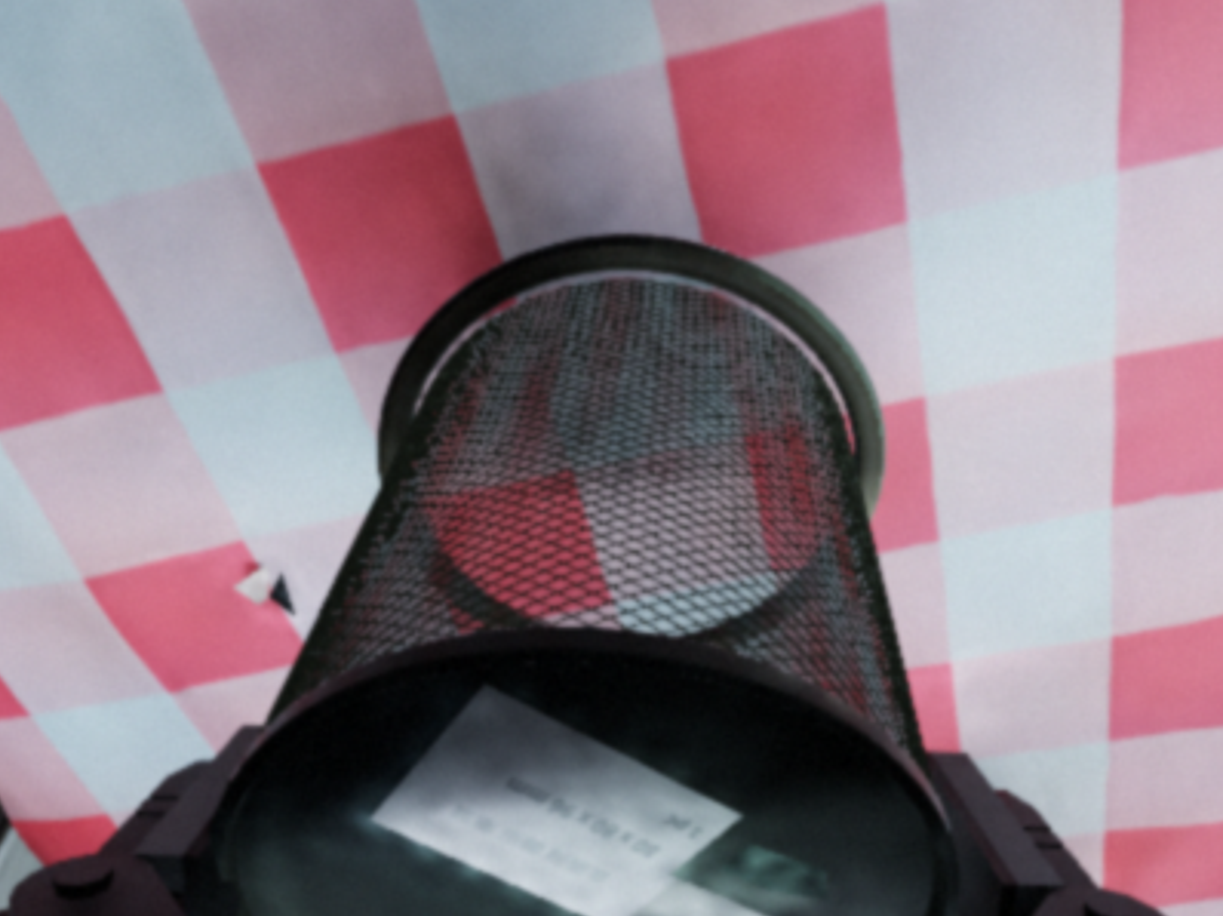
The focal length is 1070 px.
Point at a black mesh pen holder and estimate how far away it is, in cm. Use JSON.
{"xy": [563, 674], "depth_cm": 10.1}
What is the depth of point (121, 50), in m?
0.194
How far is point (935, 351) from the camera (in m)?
0.230
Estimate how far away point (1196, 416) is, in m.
0.238
